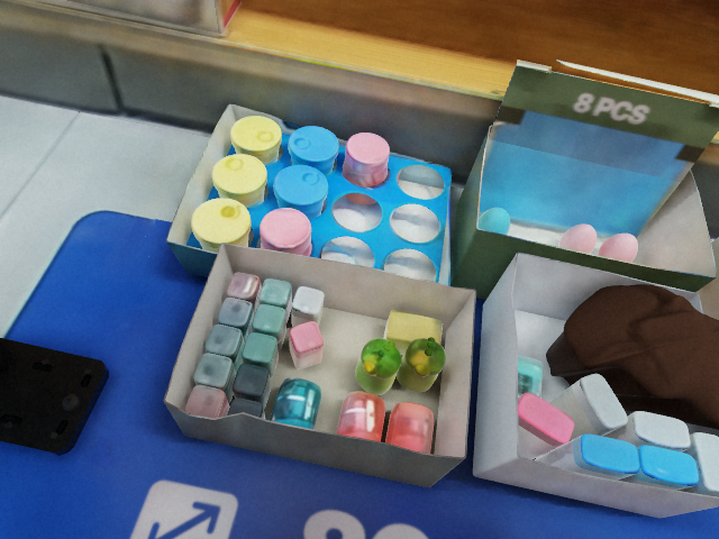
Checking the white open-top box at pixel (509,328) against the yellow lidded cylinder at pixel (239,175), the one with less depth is the white open-top box.
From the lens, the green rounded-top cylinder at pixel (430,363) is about 14.0 inches away.
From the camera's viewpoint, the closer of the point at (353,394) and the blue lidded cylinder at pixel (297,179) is the point at (353,394).
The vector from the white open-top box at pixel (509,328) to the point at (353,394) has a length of 4.9 inches.
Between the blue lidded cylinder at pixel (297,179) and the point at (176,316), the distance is 6.2 inches.
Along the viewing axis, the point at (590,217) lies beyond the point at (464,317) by 3.9 inches.
